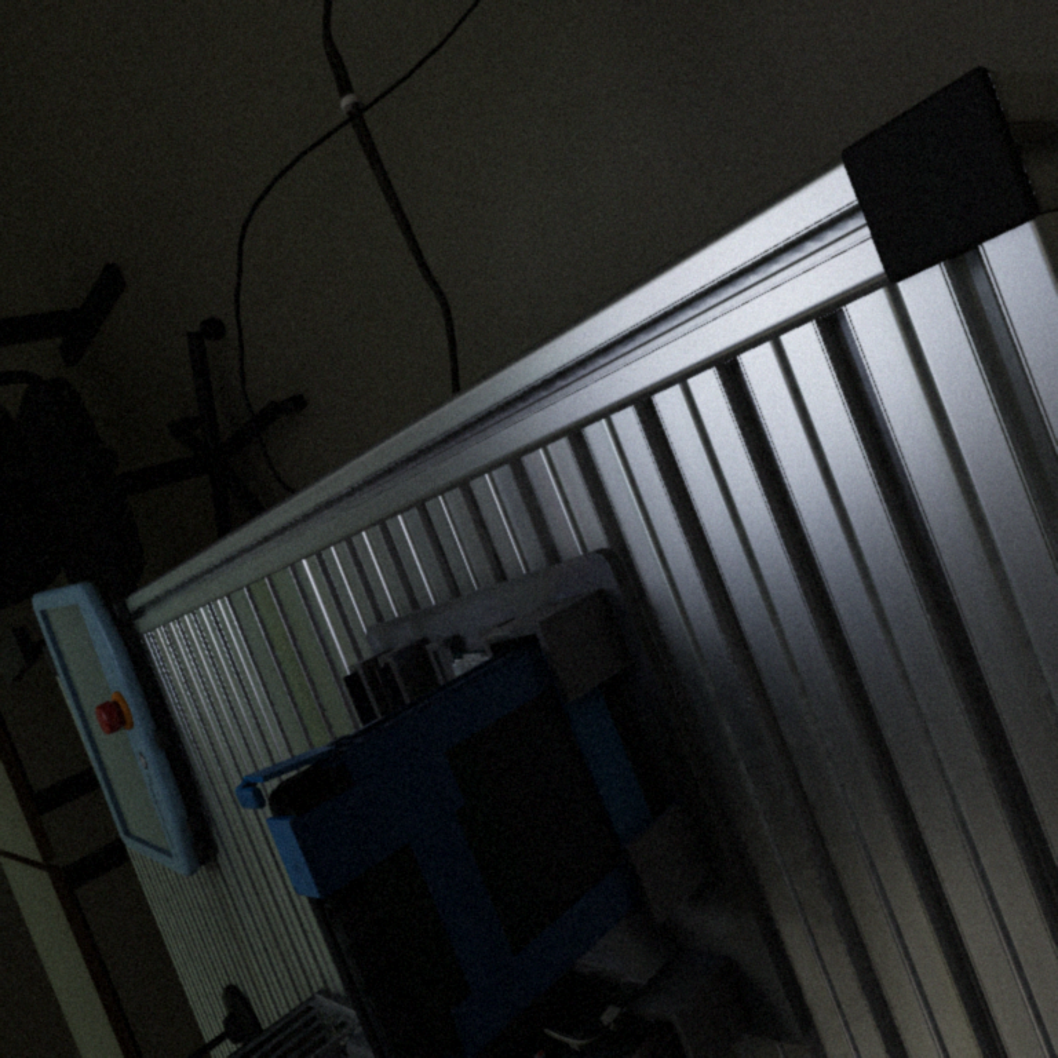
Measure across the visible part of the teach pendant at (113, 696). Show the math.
Real size ≈ 29.8 cm
Edges: (71, 584), (180, 874)
Size in the image = sqrt((180 - 71)^2 + (874 - 584)^2) = 310 px
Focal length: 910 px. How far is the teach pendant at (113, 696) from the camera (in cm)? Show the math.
Depth = focal length * real size / size in the image = 910 * 29.8 / 310 = 87.5 cm
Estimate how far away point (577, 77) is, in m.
1.285
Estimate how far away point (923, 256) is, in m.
0.248
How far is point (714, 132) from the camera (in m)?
1.161
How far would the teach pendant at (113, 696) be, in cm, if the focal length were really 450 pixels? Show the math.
Depth = focal length * real size / size in the image = 450 * 29.8 / 310 = 43.3 cm
